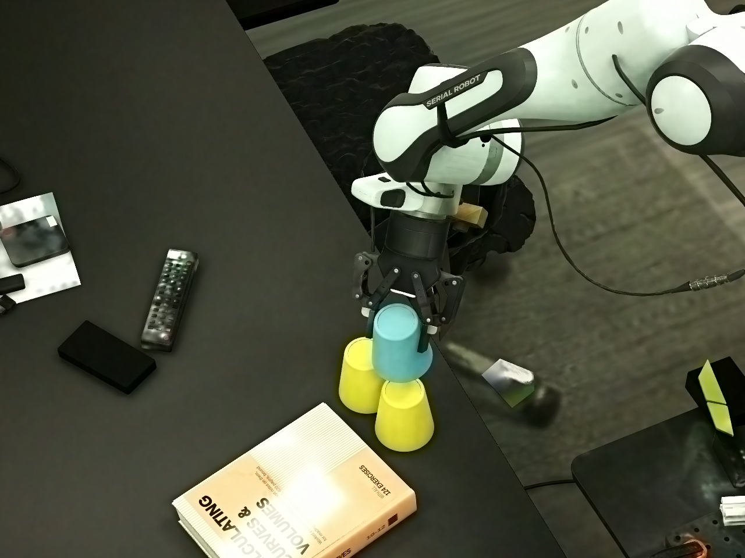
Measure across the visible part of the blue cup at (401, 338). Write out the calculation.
Physical size ≈ 10.4 cm
Opposite edges: (401, 304), (401, 383)
Size in pixels = 383 - 304 = 79 px
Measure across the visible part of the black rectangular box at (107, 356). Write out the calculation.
Physical size ≈ 6.4 cm
Opposite edges: (95, 377), (118, 338)
Size in pixels = √((118 - 95)² + (377 - 338)²) = 45 px
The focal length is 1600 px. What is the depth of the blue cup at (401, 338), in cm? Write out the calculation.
Depth = focal length · physical size / size in pixels = 1600 · 10.4 / 79 = 210.6 cm
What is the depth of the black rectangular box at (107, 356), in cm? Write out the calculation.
Depth = focal length · physical size / size in pixels = 1600 · 6.4 / 45 = 227.6 cm
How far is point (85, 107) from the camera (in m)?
2.538
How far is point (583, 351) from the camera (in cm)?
310.4
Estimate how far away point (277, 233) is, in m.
2.346
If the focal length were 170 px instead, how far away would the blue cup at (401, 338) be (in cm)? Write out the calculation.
Depth = focal length · physical size / size in pixels = 170 · 10.4 / 79 = 22.4 cm
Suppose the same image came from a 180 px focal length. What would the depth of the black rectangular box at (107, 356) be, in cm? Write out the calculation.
Depth = focal length · physical size / size in pixels = 180 · 6.4 / 45 = 25.6 cm
